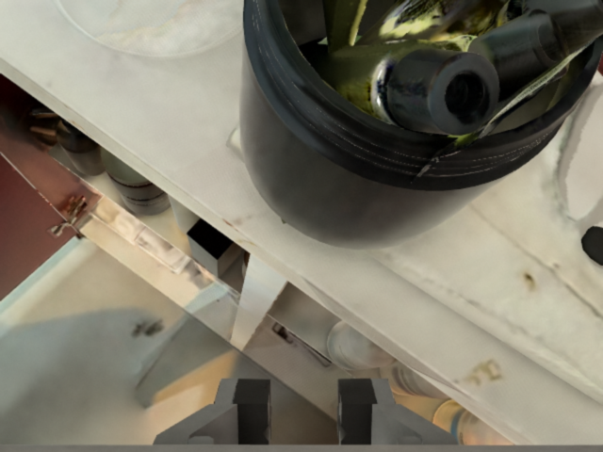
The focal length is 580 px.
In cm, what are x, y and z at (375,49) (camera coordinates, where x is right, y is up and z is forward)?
(2.1, 5.1, 16.7)

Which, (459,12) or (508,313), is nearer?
(459,12)

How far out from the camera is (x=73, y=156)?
0.948 m

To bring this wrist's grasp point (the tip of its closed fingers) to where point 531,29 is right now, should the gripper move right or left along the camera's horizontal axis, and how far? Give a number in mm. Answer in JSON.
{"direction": "right", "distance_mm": 60}

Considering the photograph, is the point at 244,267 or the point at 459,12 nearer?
the point at 459,12

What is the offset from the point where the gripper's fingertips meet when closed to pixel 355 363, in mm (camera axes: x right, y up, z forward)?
(81, -158, 705)

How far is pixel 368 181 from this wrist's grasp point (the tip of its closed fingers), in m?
0.068

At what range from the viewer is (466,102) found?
14.8 cm

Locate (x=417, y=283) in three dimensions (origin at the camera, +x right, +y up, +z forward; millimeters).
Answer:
(56, -28, 276)

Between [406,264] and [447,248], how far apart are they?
0.069 ft

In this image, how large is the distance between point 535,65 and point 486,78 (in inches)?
0.90

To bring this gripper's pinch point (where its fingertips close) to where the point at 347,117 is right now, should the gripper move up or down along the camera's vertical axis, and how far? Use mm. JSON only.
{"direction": "up", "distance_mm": 81}

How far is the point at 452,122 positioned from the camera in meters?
0.142

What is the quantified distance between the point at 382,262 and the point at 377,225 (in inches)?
2.41

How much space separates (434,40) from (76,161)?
883 millimetres

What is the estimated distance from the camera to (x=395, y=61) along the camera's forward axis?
0.503 feet

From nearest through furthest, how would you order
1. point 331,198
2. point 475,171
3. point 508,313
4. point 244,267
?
point 475,171 → point 331,198 → point 508,313 → point 244,267

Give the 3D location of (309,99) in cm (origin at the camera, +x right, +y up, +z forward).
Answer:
(0.2, 3.5, 16.2)

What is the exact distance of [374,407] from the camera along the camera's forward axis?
15.1 cm

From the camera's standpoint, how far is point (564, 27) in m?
0.165

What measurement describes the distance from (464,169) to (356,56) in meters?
0.048

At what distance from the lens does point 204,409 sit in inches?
5.88

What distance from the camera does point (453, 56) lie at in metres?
0.137

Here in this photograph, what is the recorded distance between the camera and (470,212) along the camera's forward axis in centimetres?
27.9

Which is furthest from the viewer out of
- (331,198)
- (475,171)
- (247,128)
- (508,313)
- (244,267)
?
(244,267)

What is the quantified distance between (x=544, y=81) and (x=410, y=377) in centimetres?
75.6

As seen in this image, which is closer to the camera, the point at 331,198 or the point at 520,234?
the point at 331,198
